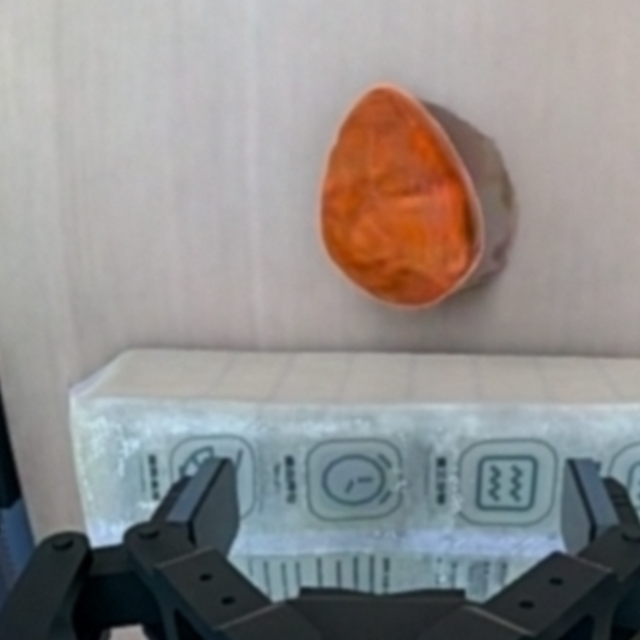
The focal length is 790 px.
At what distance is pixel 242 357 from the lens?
36.9cm

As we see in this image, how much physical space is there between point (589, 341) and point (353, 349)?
0.365 feet

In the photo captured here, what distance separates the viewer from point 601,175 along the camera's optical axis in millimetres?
333

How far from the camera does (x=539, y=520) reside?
296 millimetres

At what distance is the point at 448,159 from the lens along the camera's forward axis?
303mm

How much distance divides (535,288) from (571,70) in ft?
0.331

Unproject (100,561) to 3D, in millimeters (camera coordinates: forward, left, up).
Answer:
(159, 48, -50)

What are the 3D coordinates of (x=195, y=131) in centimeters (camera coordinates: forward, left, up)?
(35.5, 5.8, 8.7)

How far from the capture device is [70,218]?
37.5 cm

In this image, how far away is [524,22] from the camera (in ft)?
1.054

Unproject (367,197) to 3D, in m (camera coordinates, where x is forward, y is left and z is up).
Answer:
(0.296, -0.017, 0.046)

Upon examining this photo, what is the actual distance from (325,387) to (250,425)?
38 millimetres

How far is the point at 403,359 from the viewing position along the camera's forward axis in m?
0.353

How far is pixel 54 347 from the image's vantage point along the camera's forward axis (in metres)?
0.394

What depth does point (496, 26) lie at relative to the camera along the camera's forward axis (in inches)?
12.75

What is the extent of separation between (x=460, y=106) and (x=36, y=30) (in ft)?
0.675
